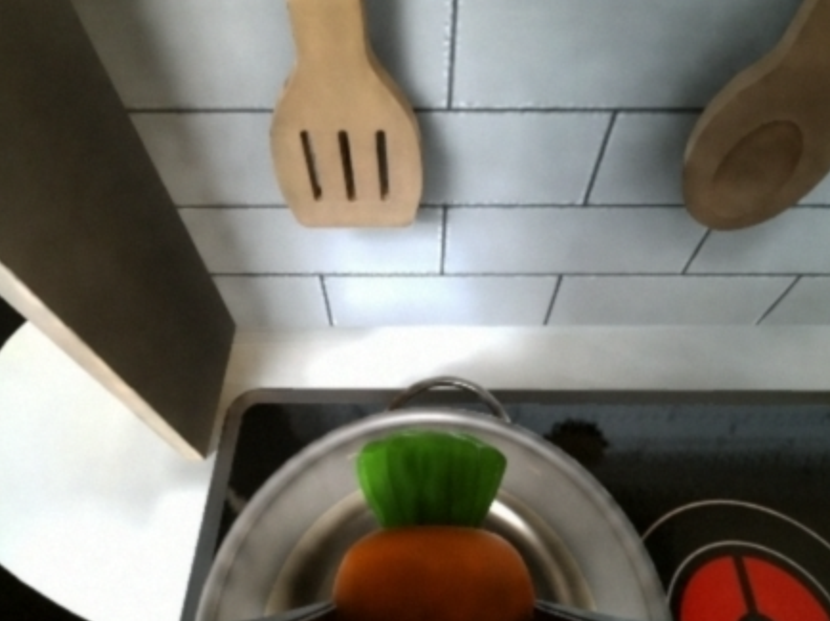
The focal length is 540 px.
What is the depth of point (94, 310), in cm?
14.6
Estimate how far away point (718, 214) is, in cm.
16.6
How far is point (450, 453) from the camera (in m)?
0.100
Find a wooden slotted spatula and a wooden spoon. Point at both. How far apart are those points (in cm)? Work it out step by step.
Wooden slotted spatula: at (341, 69), depth ~ 12.7 cm
Wooden spoon: at (827, 46), depth ~ 12.2 cm
Gap across the image ~ 11.0 cm
Depth gap = 12.7 - 12.2 = 0.5 cm
Total distance = sqrt(gap across the image**2 + depth gap**2) = sqrt(11.0**2 + 0.5**2) = 11.0 cm
